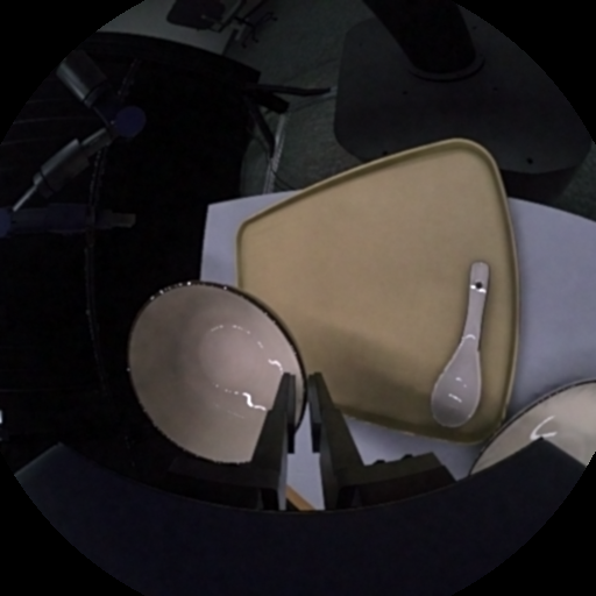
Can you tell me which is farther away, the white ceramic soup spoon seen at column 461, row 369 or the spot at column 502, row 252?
the white ceramic soup spoon seen at column 461, row 369
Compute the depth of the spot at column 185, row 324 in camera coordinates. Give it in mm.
approximately 156 mm
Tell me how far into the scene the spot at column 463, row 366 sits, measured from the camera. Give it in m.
approximately 0.150 m
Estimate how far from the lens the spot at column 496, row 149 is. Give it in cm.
approximately 21.8 cm
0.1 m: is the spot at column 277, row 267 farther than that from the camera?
yep
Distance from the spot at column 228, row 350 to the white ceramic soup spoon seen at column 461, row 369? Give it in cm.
approximately 19.0 cm
